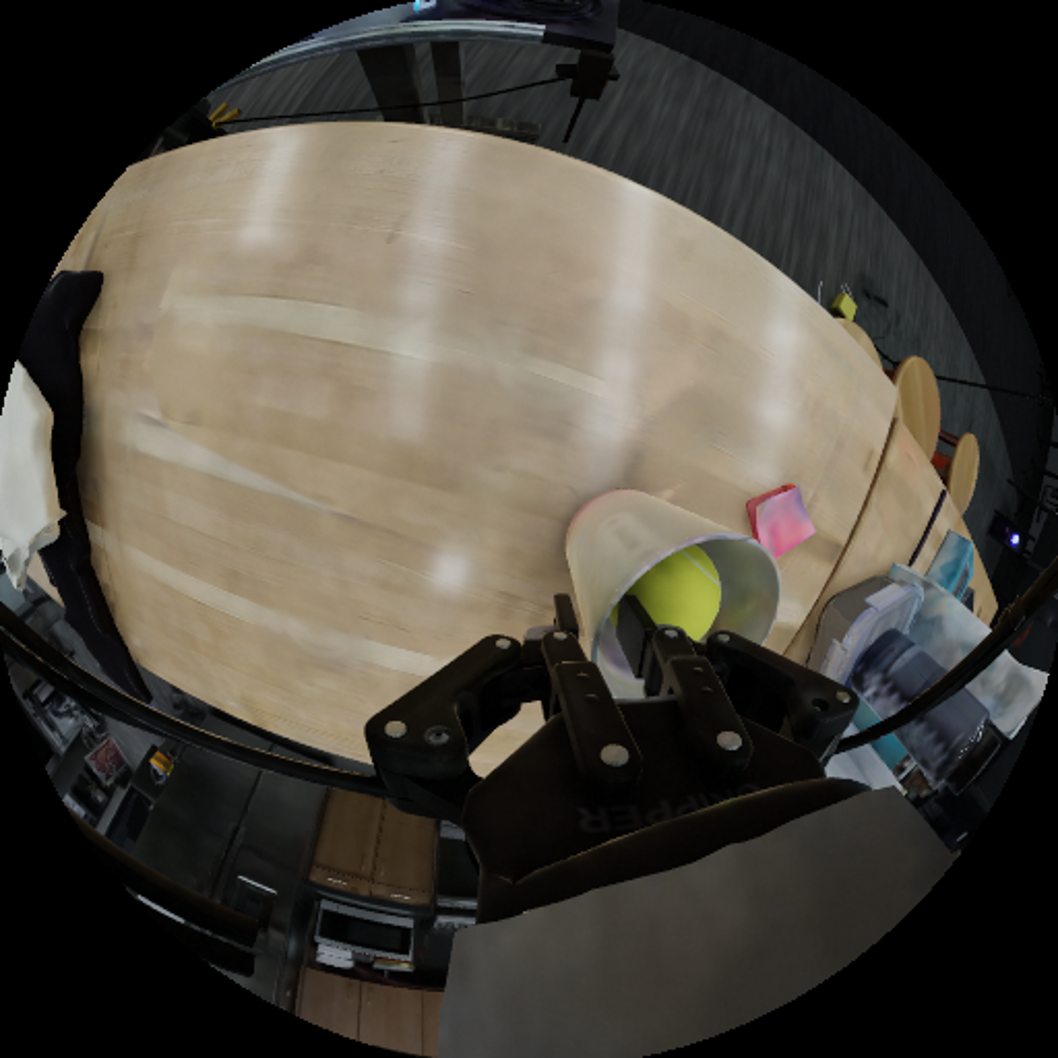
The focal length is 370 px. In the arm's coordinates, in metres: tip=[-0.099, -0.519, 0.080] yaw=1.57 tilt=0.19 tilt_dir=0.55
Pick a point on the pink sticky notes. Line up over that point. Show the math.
Pink sticky notes: pixel (786, 519)
Going straight down, the gripper lands at: (582, 588)
Offset right in the image: about 0.203 m
Offset up in the image: about 0.008 m
Image right, in the arm's axes = (cos(yaw), sin(yaw)) = (cos(1.57), sin(1.57)) = (0.001, 1.000)
Image up, in the arm's axes = (-sin(yaw), cos(yaw)) = (-1.000, 0.001)
Move = offset right * image right + offset up * image up = 0.203 * (0.001, 1.000) + 0.008 * (-1.000, 0.001) = (-0.008, 0.203) m
Target = tip + move = (-0.099, -0.519) + (-0.008, 0.203) = (-0.107, -0.316) m
Length of the move = sqrt((-0.008)^2 + 0.203^2) = 0.203 m
Already lined up (within 0.02 m)? 0.203 >= 0.02, so no
